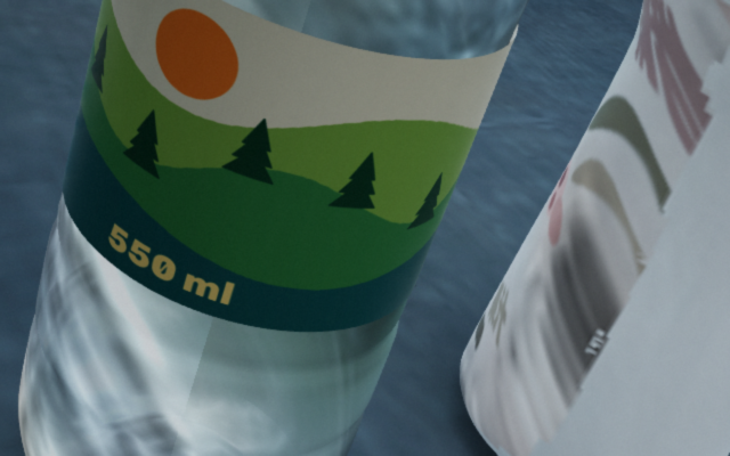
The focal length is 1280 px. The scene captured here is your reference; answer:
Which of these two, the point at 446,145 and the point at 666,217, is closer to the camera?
the point at 446,145

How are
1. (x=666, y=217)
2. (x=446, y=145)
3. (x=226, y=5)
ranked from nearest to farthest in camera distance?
(x=226, y=5), (x=446, y=145), (x=666, y=217)

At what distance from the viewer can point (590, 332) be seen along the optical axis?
10.56 inches

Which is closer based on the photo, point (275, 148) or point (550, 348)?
point (275, 148)

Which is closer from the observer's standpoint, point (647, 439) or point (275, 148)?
point (275, 148)

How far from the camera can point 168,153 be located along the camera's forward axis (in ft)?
0.621

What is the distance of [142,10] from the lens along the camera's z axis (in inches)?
7.30

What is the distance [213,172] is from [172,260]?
17 mm

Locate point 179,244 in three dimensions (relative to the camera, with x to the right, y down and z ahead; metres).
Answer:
(-0.028, 0.003, 0.195)

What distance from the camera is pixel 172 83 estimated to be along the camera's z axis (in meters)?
0.185

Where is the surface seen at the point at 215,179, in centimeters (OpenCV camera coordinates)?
(-2.2, -0.7, 18.8)

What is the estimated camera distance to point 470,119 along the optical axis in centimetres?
19.8

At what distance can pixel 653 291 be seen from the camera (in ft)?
0.856

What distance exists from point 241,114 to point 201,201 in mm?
16

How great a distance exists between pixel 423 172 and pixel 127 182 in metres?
0.045

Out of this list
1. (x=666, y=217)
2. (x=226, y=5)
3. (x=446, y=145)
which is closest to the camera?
(x=226, y=5)

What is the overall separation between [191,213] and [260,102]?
22 millimetres

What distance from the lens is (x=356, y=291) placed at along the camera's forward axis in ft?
0.668

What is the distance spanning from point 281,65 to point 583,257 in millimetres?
111

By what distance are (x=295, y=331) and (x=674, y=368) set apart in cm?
9.8

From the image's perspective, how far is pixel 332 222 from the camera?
0.192 metres

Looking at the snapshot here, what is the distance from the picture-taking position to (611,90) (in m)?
0.270

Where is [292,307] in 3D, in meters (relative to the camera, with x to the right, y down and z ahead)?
(-0.011, 0.012, 0.200)
